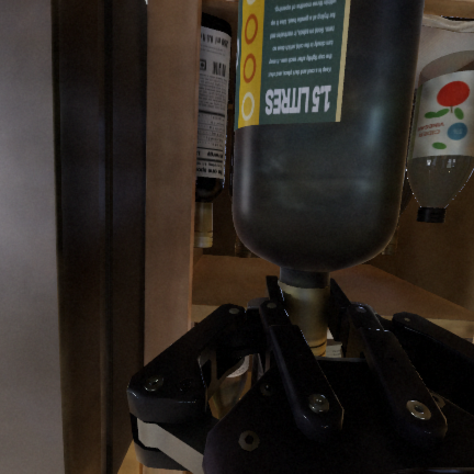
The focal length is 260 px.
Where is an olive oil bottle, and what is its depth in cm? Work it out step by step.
Location: (338, 106)
Edge pixels: (234, 139), (407, 145)
Apparent size = √((407 − 234)² + (145 − 139)²) = 173 px
Real size ≈ 7.1 cm
Distance = focal length × real size ÷ apparent size = 260 × 7.1 ÷ 173 = 10.7 cm
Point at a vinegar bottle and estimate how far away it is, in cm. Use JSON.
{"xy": [443, 164], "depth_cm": 29.1}
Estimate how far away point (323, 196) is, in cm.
10.7
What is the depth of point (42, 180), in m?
0.130
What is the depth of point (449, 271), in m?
0.336
